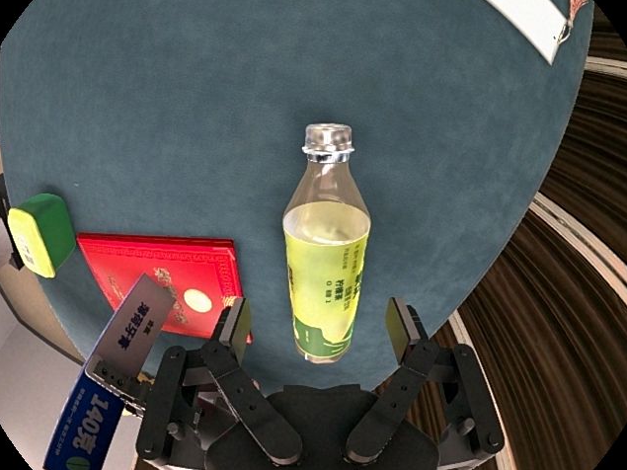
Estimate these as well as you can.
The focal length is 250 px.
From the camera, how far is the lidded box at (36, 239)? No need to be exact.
15 centimetres
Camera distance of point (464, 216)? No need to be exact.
21 centimetres
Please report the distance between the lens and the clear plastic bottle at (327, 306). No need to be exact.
18 centimetres
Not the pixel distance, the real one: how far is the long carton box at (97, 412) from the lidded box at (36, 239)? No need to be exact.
19 centimetres
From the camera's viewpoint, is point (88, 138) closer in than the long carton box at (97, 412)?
No
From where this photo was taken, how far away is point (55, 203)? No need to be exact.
18 centimetres
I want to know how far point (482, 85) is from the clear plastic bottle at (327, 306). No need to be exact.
22 centimetres
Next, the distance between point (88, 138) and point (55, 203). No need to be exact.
10 centimetres
